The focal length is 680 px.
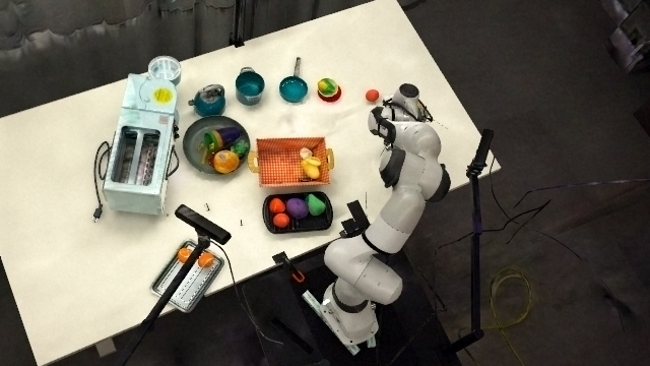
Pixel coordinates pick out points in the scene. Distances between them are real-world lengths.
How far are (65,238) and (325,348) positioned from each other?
3.179 ft

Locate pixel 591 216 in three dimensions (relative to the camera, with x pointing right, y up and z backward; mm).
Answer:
(1410, -175, -3585)

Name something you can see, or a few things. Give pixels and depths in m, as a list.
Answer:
- teal frying pan (294, 90): 2.715 m
- checkered container (271, 164): 2.519 m
- yellow fruit (309, 169): 2.493 m
- purple cup (229, 136): 2.515 m
- teal pot (249, 96): 2.581 m
- black power cord (98, 212): 2.367 m

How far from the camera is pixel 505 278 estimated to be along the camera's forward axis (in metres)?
3.362

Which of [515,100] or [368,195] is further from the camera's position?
[515,100]

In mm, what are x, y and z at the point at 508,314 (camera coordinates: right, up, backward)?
(889, -638, -3286)

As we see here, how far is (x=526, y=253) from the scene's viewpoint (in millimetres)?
3435

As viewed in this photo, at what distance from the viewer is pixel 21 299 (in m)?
2.228

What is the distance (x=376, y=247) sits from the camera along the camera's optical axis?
1946 millimetres

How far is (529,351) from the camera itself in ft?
10.586

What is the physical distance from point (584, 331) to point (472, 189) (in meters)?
1.477

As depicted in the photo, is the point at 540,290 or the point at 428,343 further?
the point at 540,290

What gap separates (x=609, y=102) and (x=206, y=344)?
8.637 ft

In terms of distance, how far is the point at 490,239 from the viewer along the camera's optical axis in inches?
135.28

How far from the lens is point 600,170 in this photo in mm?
3712

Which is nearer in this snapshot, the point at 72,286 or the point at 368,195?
the point at 72,286

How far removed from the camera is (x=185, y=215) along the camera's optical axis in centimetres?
190.7

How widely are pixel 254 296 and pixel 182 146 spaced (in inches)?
24.86
